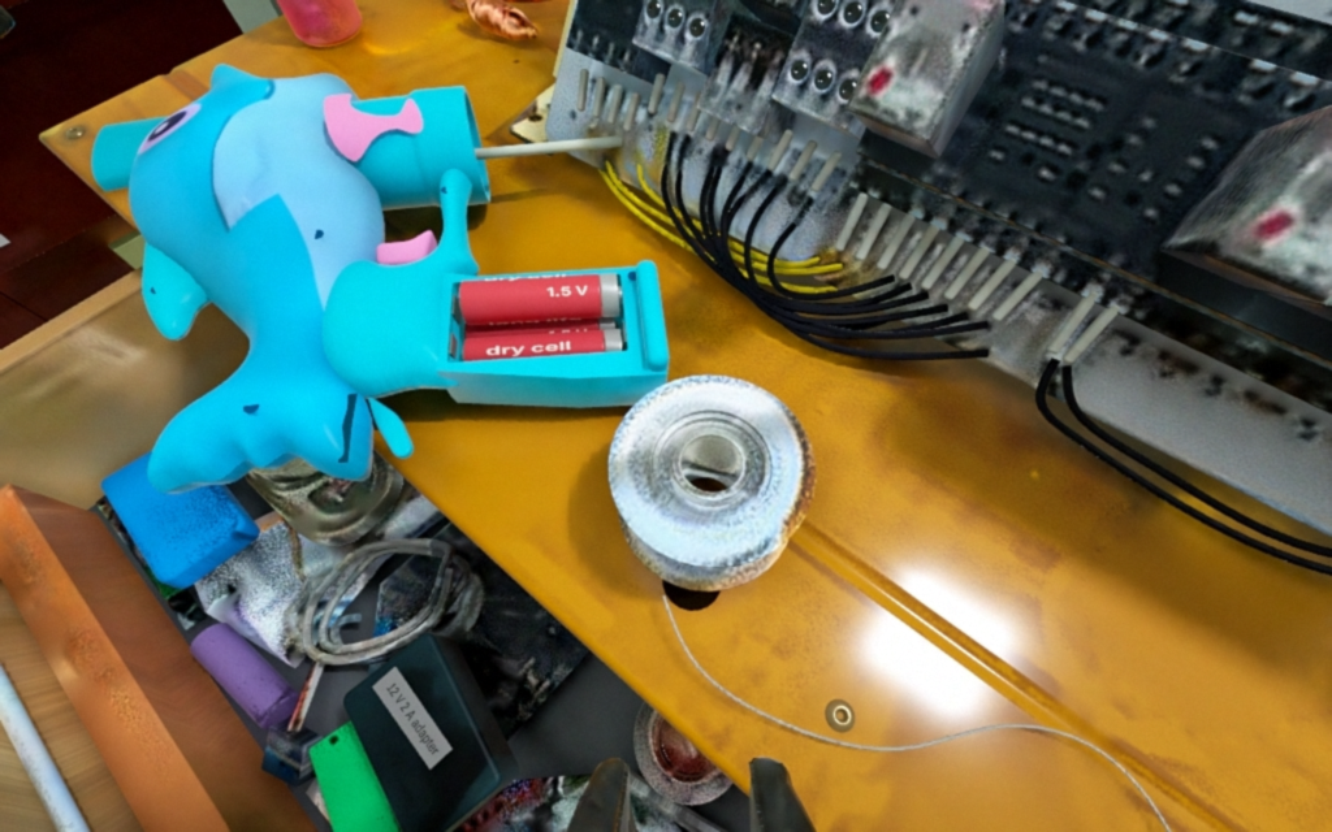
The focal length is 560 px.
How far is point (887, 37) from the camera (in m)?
0.126
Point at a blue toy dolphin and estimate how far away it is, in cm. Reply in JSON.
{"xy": [289, 241], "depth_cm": 17.0}
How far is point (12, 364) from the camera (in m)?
0.259
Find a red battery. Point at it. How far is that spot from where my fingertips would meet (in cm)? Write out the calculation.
Where the fingertips would meet: pixel (690, 787), depth ~ 8.7 cm
Red battery: pixel (583, 298), depth ~ 17.9 cm
Forward = object depth - fingertip depth = 17.9 - 8.7 = 9.2 cm
Right of the fingertips ~ -3.0 cm
Down from the fingertips ~ -9.6 cm
Distance = sqrt(forward**2 + right**2 + down**2) = sqrt(9.2**2 + (-3.0)**2 + (-9.6)**2) = 13.6 cm
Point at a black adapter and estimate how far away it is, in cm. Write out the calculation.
Location: (429, 781)
Edge pixels: (389, 659), (469, 816)
Span in the image = sqrt((469 - 389)**2 + (816 - 659)**2) = 176 px
Actual span ~ 7.0 cm
Distance from the camera = focal length * actual span / span in the image = 560 * 7.0 / 176 = 22.3 cm
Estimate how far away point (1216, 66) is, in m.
0.129
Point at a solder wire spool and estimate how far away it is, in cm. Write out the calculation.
Location: (714, 410)
Edge pixels: (647, 568), (765, 390)
Span in the image = sqrt((765 - 647)**2 + (568 - 390)**2) = 214 px
Actual span ~ 6.3 cm
Distance from the camera = focal length * actual span / span in the image = 560 * 6.3 / 214 = 16.5 cm
